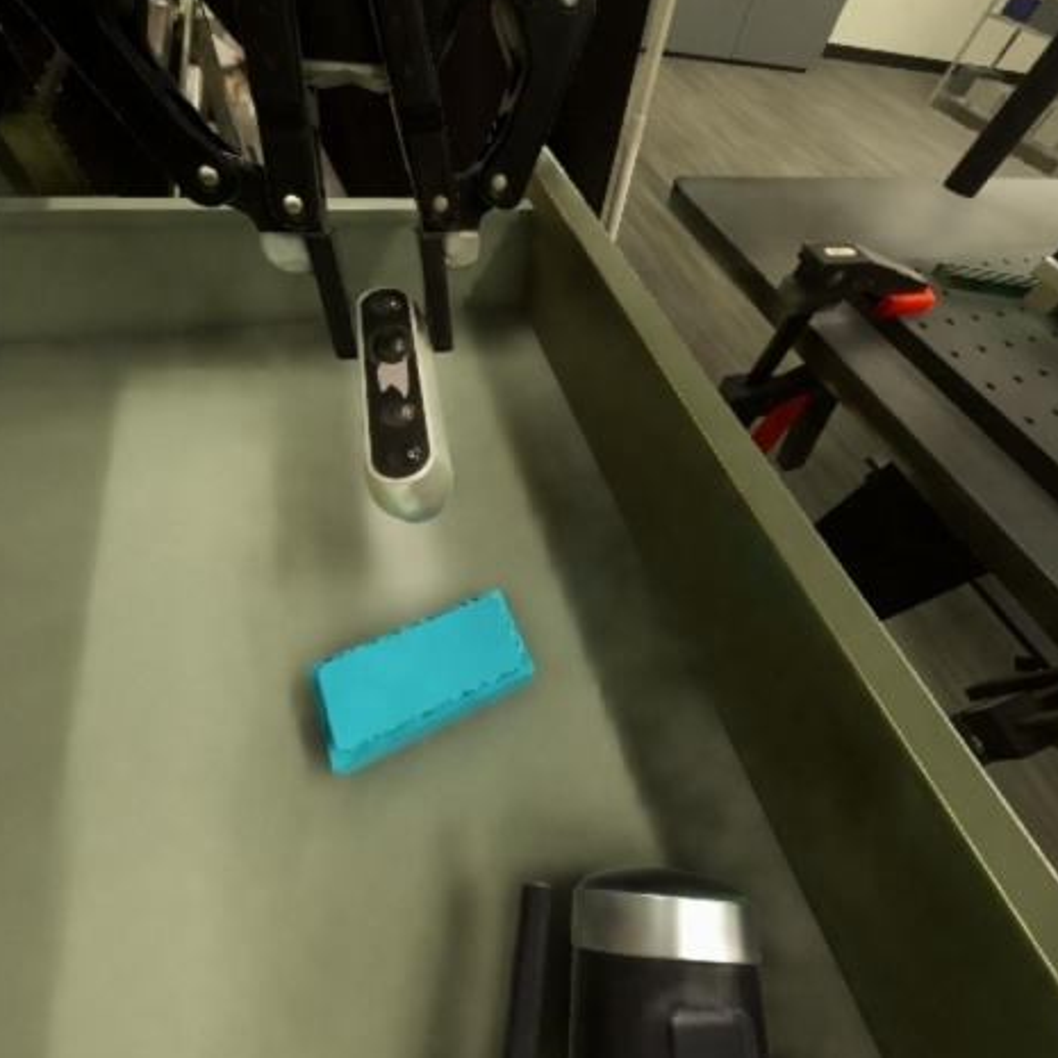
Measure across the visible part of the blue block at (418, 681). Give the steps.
Actual size ≈ 3.5 cm
Edges: (397, 630), (438, 730)
Size in pixels = sqrt((438 - 397)^2 + (730 - 630)^2) = 108 px
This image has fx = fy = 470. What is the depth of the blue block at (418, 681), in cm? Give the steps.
Depth = focal length * actual size / size in pixels = 470 * 3.5 / 108 = 15.2 cm
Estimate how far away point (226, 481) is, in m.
0.198
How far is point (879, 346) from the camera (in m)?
0.284
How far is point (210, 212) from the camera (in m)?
0.200
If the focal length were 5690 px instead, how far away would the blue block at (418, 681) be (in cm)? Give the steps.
Depth = focal length * actual size / size in pixels = 5690 * 3.5 / 108 = 184.4 cm
